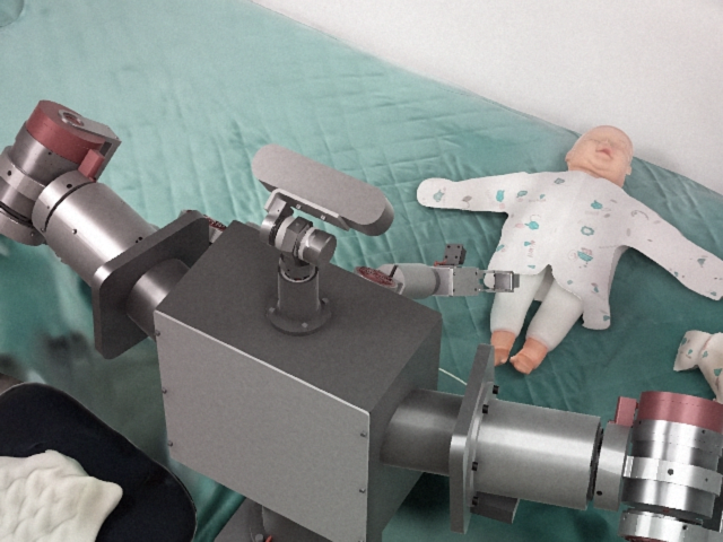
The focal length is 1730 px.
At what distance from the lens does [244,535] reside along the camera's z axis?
2190 millimetres

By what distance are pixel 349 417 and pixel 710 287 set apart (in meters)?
1.060

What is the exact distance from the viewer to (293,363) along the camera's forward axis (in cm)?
183.8

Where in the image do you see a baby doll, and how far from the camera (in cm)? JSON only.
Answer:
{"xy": [543, 237], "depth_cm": 266.9}

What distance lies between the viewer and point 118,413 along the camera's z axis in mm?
3029

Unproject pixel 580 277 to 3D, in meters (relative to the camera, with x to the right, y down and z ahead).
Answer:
(0.334, 0.009, 2.639)

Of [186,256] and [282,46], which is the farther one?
[282,46]

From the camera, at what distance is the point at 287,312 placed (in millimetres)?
1859

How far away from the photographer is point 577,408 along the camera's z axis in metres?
2.572

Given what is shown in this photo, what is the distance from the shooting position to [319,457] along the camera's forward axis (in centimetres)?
190.4

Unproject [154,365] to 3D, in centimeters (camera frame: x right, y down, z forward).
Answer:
(-35.0, 15.9, 291.6)

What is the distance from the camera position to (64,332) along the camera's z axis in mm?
3044

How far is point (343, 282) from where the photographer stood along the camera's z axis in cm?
191.4

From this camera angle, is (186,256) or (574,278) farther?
(574,278)

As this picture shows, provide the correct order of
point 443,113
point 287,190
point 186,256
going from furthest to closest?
point 443,113 > point 186,256 > point 287,190

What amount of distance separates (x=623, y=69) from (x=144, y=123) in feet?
2.673

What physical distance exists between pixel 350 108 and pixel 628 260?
1.861 feet

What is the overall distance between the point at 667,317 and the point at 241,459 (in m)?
0.930
